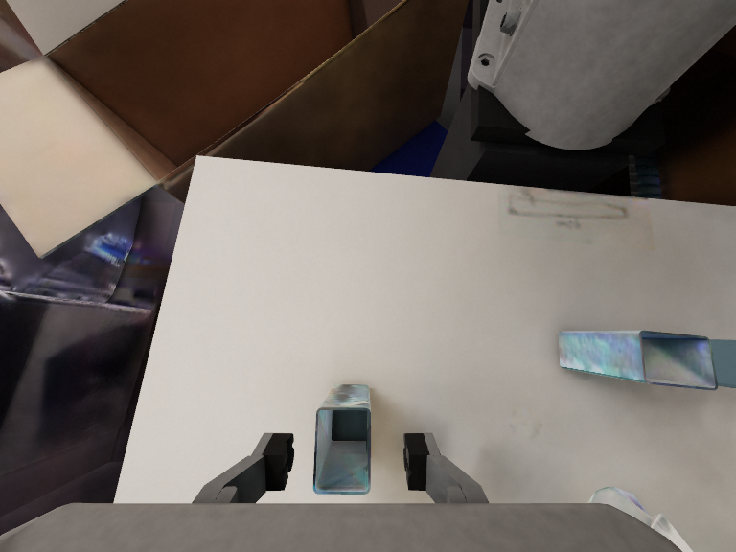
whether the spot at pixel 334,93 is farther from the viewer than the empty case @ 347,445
Yes
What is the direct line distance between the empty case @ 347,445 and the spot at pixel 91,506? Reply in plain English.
Between the empty case @ 347,445 and the spot at pixel 91,506, the distance is 140 mm.
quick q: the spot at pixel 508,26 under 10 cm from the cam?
No
